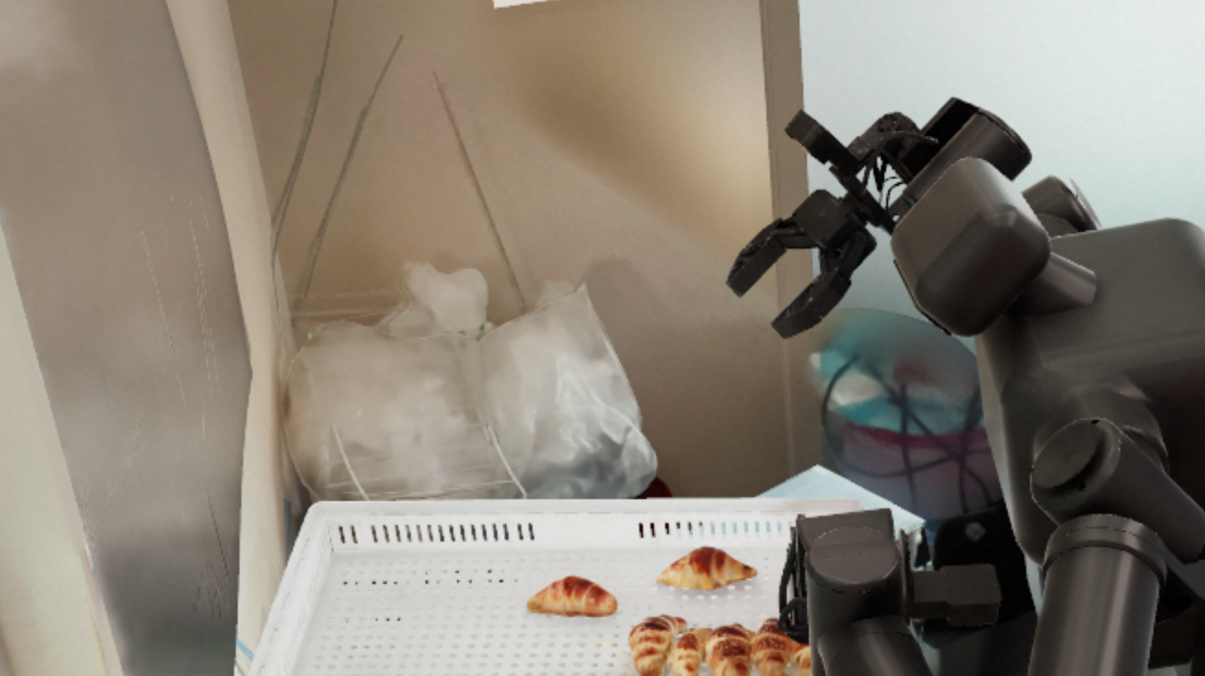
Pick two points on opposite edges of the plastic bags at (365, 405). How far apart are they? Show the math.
Real span ≈ 31.0 cm
Edge pixels: (284, 423), (484, 380)
Span in the image = √((484 − 284)² + (423 − 380)²) = 205 px
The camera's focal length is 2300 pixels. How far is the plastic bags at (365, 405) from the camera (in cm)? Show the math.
Depth = focal length × real span / span in the image = 2300 × 31.0 / 205 = 347.8 cm
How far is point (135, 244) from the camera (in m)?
2.479
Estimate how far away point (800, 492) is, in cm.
350.3
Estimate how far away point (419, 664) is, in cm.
239.8
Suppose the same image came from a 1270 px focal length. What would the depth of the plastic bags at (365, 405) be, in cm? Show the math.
Depth = focal length × real span / span in the image = 1270 × 31.0 / 205 = 192.0 cm
